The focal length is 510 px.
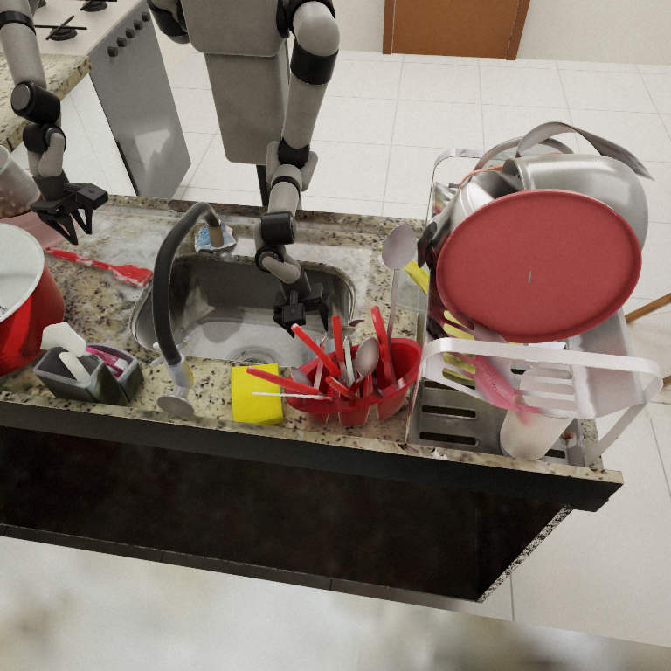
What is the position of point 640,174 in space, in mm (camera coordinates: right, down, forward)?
(429, -227, 721)

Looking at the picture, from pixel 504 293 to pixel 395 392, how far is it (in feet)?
0.69

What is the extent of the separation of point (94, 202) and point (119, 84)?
4.234 feet

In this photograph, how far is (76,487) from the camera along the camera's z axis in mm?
1562

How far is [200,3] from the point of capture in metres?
1.01

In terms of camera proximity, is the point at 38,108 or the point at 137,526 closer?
the point at 38,108

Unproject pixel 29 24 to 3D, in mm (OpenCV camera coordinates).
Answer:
(-570, -578, 954)

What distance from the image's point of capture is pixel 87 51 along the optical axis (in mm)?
1770

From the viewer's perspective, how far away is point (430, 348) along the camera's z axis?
61.0cm

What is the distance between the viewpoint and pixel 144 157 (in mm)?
2212

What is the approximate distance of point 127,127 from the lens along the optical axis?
205.3 cm

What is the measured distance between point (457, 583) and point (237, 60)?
139.4 cm

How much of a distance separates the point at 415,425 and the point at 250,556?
845 millimetres

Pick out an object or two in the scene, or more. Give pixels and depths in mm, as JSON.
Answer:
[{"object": "red spatula", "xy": [138, 277], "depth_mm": 1080}, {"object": "white utensil", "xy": [54, 336], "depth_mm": 788}, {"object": "red lid", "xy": [582, 229], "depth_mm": 605}, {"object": "metal dish rack", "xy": [454, 408], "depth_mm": 874}]

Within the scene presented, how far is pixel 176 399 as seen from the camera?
72.0 cm

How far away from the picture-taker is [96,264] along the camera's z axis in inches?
43.51

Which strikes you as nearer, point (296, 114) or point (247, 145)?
point (296, 114)

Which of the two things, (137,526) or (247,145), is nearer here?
(247,145)
